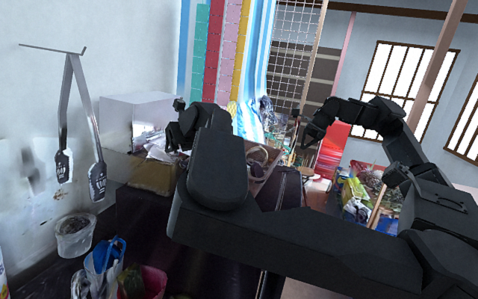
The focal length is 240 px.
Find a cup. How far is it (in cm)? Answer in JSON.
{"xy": [73, 243], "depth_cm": 60.2}
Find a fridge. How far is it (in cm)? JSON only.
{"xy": [291, 178], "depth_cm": 95.1}
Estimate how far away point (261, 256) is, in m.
0.296
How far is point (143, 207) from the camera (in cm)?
66.4
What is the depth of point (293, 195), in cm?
81.6
